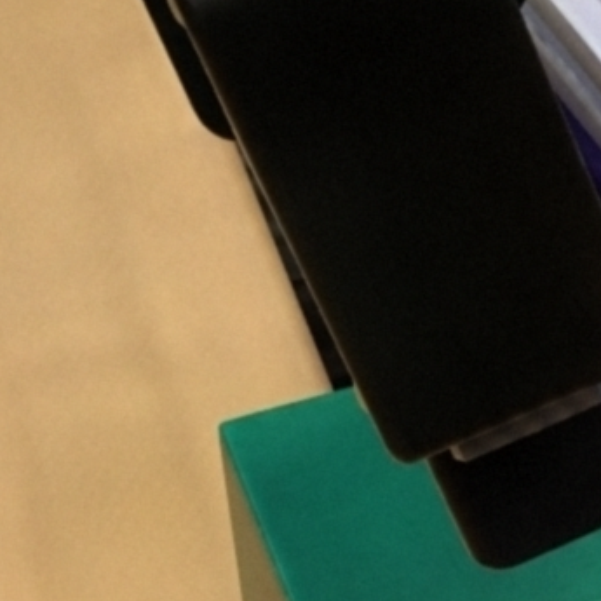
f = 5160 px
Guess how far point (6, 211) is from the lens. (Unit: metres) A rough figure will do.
It's 0.95 m away.
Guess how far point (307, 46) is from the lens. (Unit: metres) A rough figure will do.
It's 0.44 m away.
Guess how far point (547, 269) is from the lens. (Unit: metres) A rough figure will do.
It's 0.46 m away.
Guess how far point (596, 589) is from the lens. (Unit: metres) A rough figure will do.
It's 0.57 m away.
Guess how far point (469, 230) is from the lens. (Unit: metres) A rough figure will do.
It's 0.46 m away.
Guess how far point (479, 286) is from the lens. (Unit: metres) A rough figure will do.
It's 0.46 m away.
